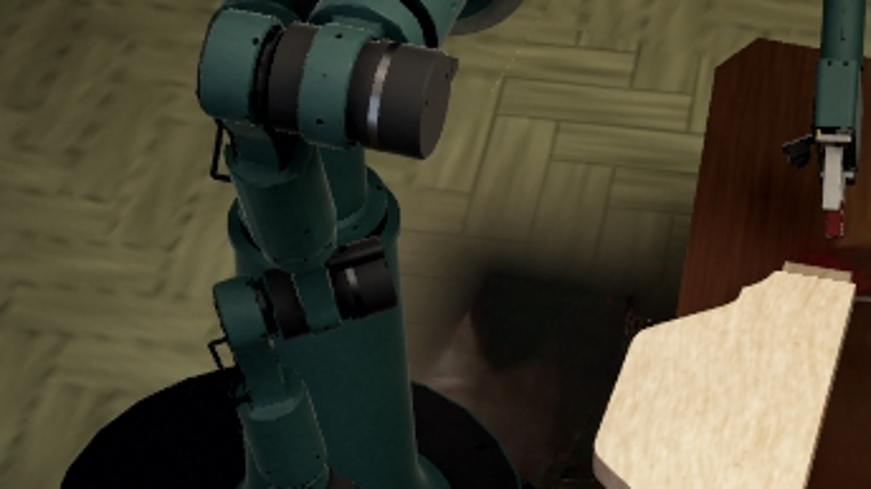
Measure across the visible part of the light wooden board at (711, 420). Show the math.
Physical span ≈ 21.3 cm
Opposite edges: (612, 395), (816, 448)
Apparent span = √((816 - 612)² + (448 - 395)²) = 211 px
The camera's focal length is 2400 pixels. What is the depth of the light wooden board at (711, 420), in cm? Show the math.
Depth = focal length × physical span / apparent span = 2400 × 21.3 / 211 = 242.3 cm
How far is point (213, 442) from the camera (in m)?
2.513
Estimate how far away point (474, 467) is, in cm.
255.5
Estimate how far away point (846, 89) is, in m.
2.484
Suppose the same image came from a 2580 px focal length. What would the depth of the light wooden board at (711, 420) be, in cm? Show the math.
Depth = focal length × physical span / apparent span = 2580 × 21.3 / 211 = 260.4 cm
